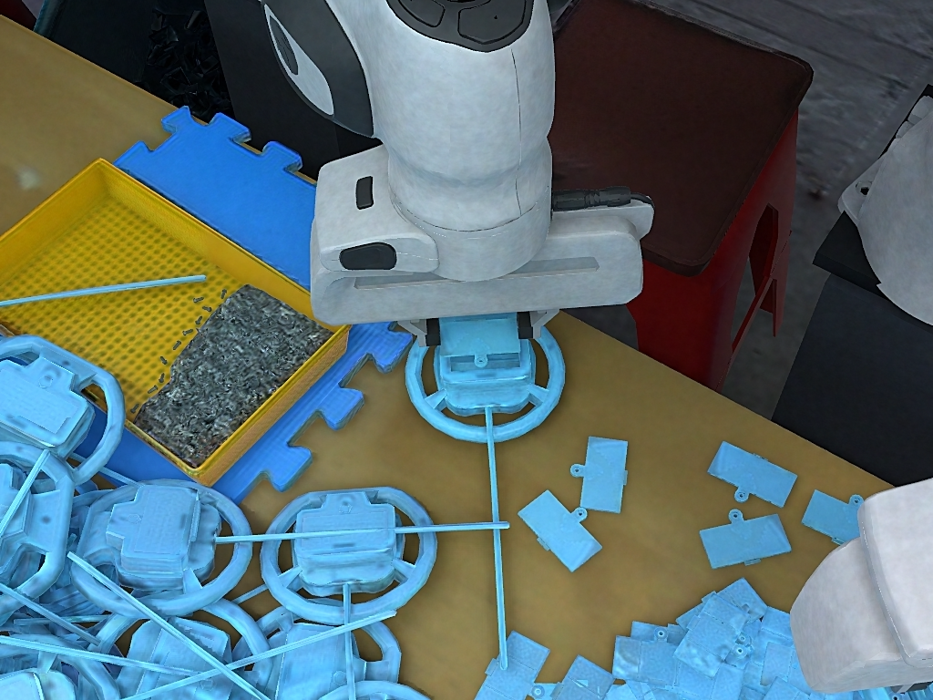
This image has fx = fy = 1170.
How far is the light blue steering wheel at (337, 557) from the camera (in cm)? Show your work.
Real span ≈ 10.7 cm
Opposite edges: (260, 563), (436, 550)
Span in the image = √((436 - 260)² + (563 - 550)²) = 176 px
Depth = focal length · real span / span in the image = 1170 · 10.7 / 176 = 71.1 cm
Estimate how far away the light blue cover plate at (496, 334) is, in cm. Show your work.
Real span ≈ 5.2 cm
Opposite edges: (441, 344), (520, 341)
Span in the image = √((520 - 441)² + (344 - 341)²) = 79 px
Depth = focal length · real span / span in the image = 1170 · 5.2 / 79 = 77.0 cm
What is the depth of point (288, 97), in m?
1.106
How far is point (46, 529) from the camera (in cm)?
66.2
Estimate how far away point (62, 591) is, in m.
0.680
